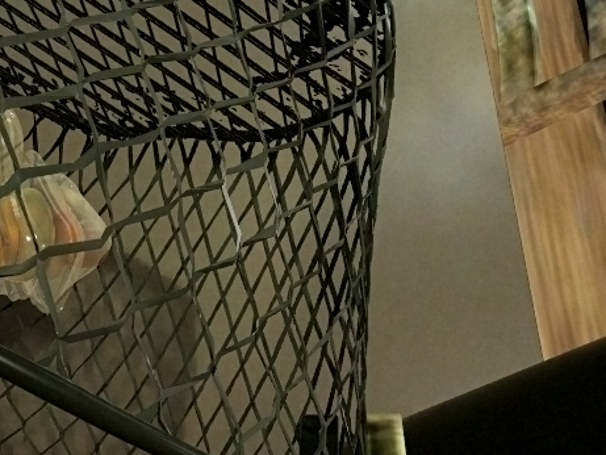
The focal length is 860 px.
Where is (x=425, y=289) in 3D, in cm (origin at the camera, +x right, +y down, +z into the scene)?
(6.5, 3.3, 45.9)

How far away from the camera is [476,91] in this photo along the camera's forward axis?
58.2 cm

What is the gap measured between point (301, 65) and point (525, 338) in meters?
0.328

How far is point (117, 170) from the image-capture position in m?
0.368

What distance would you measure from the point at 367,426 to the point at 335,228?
277 millimetres

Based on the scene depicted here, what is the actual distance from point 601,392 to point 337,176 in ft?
0.428

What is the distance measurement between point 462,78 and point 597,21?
0.295 m

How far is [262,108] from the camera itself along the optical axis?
0.441 meters

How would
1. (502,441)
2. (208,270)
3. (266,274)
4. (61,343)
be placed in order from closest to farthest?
(61,343)
(208,270)
(502,441)
(266,274)

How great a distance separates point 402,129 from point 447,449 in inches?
10.37

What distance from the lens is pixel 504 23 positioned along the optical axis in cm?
88.1

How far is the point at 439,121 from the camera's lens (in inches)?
21.18

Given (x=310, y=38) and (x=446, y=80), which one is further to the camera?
(x=446, y=80)

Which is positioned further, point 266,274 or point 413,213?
point 413,213

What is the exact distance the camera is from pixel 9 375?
0.088 metres

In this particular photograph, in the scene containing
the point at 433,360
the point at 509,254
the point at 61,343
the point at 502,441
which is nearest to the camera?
the point at 61,343

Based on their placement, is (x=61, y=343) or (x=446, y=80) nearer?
(x=61, y=343)

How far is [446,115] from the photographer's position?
0.546 meters

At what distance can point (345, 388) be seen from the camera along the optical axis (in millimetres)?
395

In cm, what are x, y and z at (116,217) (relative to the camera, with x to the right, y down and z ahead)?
(-7.6, -0.4, 35.8)

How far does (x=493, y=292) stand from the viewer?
1.627 feet

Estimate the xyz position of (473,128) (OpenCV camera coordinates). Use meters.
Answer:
(0.112, -0.065, 0.560)

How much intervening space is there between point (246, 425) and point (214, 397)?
18 millimetres
